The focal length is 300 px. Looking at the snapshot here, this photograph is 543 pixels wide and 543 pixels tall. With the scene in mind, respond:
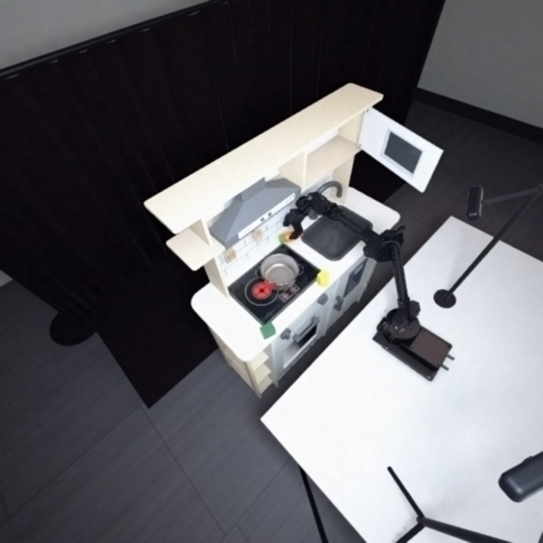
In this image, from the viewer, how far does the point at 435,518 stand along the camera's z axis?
713mm

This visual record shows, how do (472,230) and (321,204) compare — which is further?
(472,230)

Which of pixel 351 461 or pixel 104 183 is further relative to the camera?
pixel 104 183

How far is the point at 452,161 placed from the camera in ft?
7.085

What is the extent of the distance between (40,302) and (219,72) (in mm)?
1529

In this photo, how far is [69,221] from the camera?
125.6 centimetres

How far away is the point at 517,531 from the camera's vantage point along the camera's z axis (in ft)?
2.273

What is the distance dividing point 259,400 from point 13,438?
3.443ft

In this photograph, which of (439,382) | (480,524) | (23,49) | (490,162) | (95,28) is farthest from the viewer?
(490,162)

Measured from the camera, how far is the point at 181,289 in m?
1.634

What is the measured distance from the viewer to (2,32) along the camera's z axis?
3.843ft

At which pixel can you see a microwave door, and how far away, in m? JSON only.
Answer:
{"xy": [409, 150], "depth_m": 0.783}

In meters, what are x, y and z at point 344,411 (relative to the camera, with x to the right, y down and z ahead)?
(0.209, 0.404, 0.855)

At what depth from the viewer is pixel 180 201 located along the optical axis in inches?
25.02

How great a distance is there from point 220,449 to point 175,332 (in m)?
0.577

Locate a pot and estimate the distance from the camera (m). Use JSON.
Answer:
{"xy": [282, 278], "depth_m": 0.982}

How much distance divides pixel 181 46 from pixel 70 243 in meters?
0.936

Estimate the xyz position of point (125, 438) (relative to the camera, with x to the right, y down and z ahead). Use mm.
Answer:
(-605, 693, 1236)

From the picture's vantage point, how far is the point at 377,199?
196.2cm
